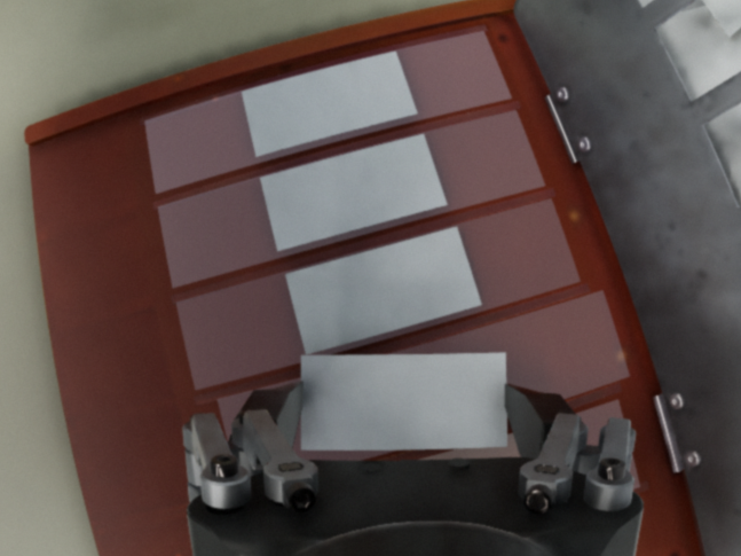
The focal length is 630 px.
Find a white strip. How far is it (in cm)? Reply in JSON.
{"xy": [393, 384], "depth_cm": 22.6}
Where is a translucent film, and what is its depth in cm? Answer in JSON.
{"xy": [220, 226], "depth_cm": 27.1}
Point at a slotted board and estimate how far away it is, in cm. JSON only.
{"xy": [717, 503], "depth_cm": 22.1}
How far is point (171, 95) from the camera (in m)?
0.29
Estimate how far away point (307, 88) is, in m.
0.28
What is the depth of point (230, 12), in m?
0.31
